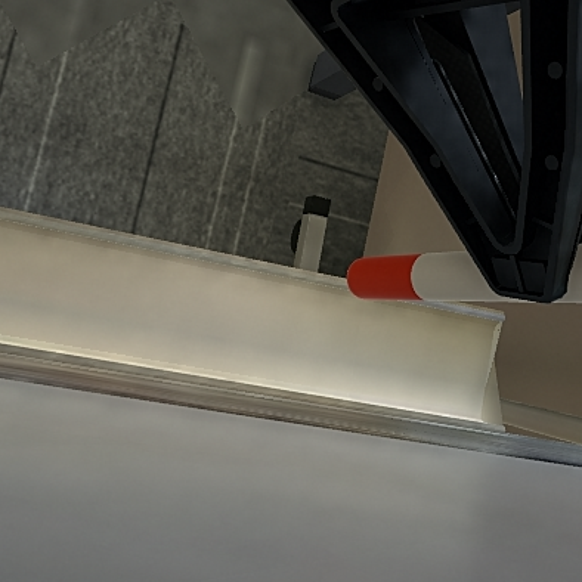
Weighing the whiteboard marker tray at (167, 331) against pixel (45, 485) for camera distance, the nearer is pixel (45, 485).
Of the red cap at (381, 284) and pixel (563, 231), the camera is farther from the red cap at (381, 284).
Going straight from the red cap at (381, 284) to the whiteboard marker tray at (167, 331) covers 8 centimeters.
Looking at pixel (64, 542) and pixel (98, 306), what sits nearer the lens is pixel (64, 542).
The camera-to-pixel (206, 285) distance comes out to 27 centimeters.
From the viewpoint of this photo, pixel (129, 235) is 25 centimeters away.
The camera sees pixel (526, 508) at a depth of 18 centimeters.
